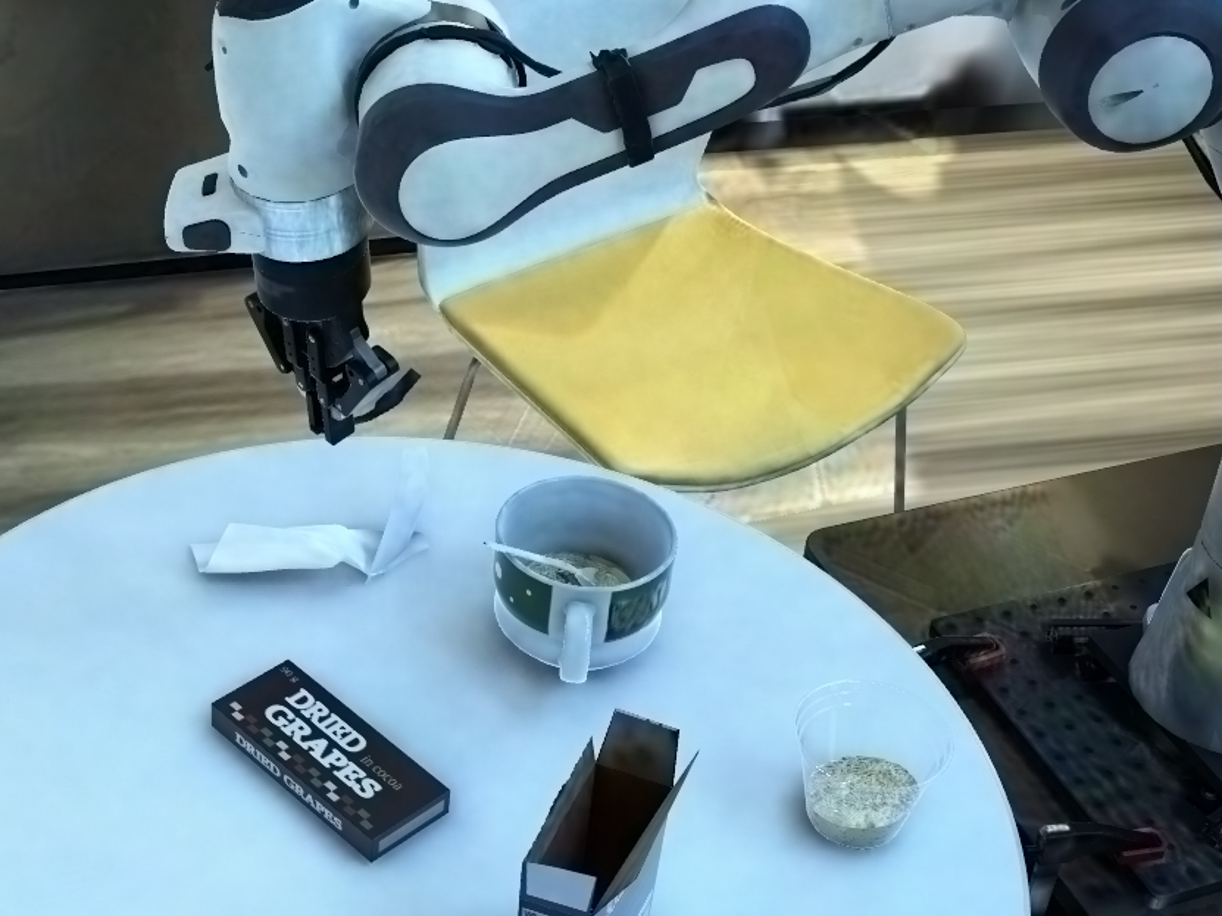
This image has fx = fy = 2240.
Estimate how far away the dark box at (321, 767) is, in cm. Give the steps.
True size ≈ 6.9 cm
Endpoints: (295, 798), (363, 719)
Size in the image = √((363 - 295)² + (798 - 719)²) = 104 px
Distance from the camera = focal length · true size / size in the image = 2240 · 6.9 / 104 = 148.6 cm
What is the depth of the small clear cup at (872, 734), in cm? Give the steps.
True size ≈ 10.0 cm
Endpoints: (809, 818), (907, 689)
Size in the image = √((907 - 809)² + (818 - 689)²) = 162 px
Distance from the camera = focal length · true size / size in the image = 2240 · 10.0 / 162 = 138.3 cm
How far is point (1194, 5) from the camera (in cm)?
122.1
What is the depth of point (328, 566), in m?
1.538
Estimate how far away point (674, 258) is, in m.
2.480
